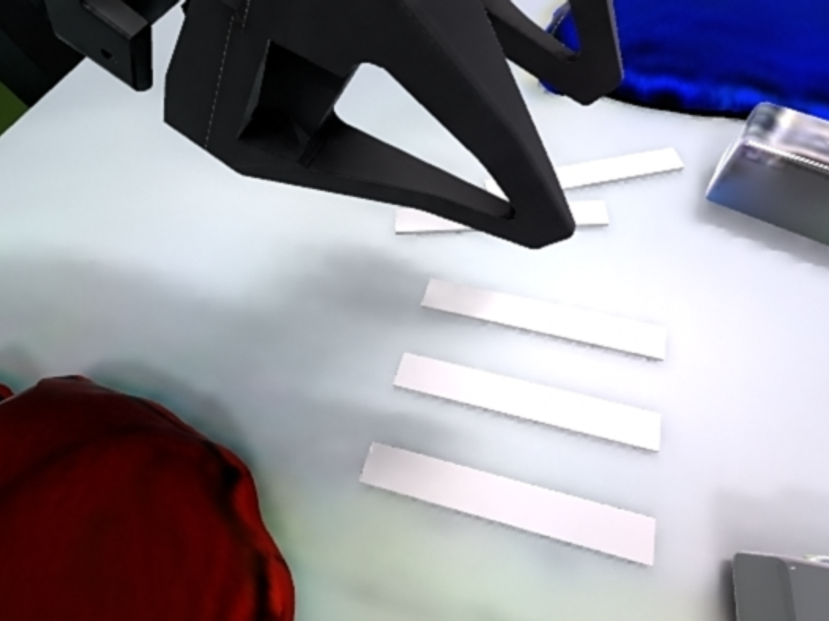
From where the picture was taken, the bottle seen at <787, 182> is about 19.2 centimetres away.
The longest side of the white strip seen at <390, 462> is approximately 11.2 centimetres.
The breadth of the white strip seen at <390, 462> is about 1.6 centimetres.
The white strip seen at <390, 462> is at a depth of 16.3 centimetres.
